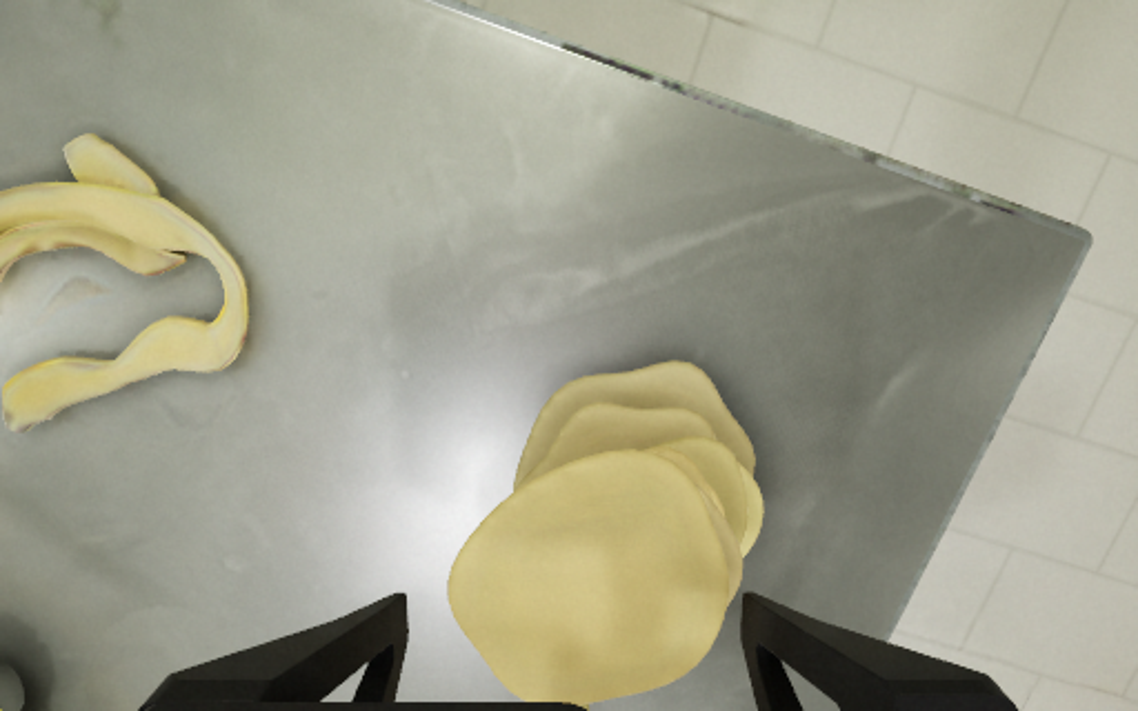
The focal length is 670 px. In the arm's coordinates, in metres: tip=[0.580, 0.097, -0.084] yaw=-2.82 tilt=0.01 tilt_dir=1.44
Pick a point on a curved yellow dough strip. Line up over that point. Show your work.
Curved yellow dough strip: pixel (43, 214)
Going straight down, the gripper lands at: (574, 599)
Gap right in the picture ~ -0.149 m
Gap up in the picture ~ 0.104 m
Picture right, in the arm's axes = (cos(yaw), sin(yaw)) = (cos(-2.82), sin(-2.82)) = (-0.949, -0.316)
Picture up, in the arm's axes = (-sin(yaw), cos(yaw)) = (0.316, -0.949)
Move = gap right * picture right + gap up * picture up = -0.149 * (-0.949, -0.316) + 0.104 * (0.316, -0.949) = (0.174, -0.052) m
Target = tip + move = (0.580, 0.097) + (0.174, -0.052) = (0.754, 0.045) m
Length of the move = sqrt(0.174**2 + (-0.052)**2) = 0.182 m
Already lined up (within 0.02 m)? 0.182 >= 0.02, so no
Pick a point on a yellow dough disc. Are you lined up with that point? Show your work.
Yellow dough disc: pixel (607, 554)
Going straight down, the gripper lands at: (574, 599)
Gap right in the picture ~ 0.009 m
Gap up in the picture ~ 0.014 m
Picture right, in the arm's axes = (cos(yaw), sin(yaw)) = (cos(-2.82), sin(-2.82)) = (-0.949, -0.316)
Picture up, in the arm's axes = (-sin(yaw), cos(yaw)) = (0.316, -0.949)
Move = gap right * picture right + gap up * picture up = 0.009 * (-0.949, -0.316) + 0.014 * (0.316, -0.949) = (-0.004, -0.016) m
Target = tip + move = (0.580, 0.097) + (-0.004, -0.016) = (0.576, 0.081) m
Length of the move = sqrt((-0.004)**2 + (-0.016)**2) = 0.016 m
Lined up (within 0.02 m)? 0.016 < 0.02, so yes
